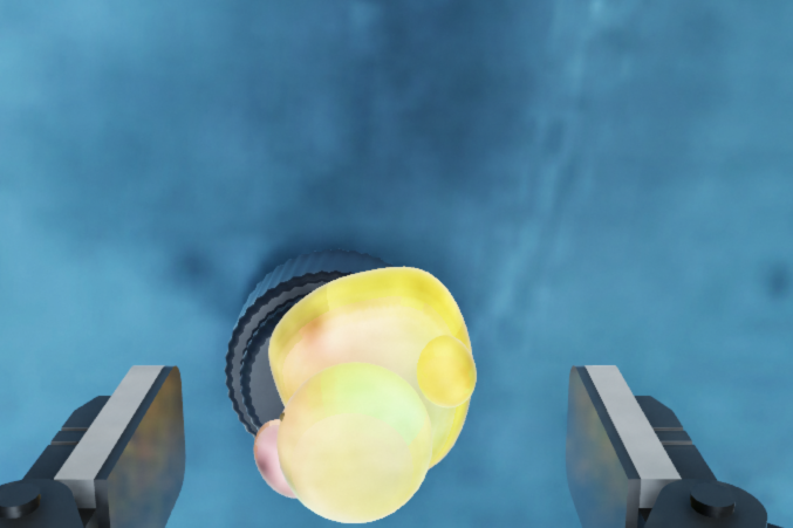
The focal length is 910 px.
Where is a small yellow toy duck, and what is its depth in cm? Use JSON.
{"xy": [387, 424], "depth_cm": 13.1}
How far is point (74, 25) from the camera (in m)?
0.174
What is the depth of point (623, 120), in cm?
17.7
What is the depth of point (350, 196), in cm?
18.1
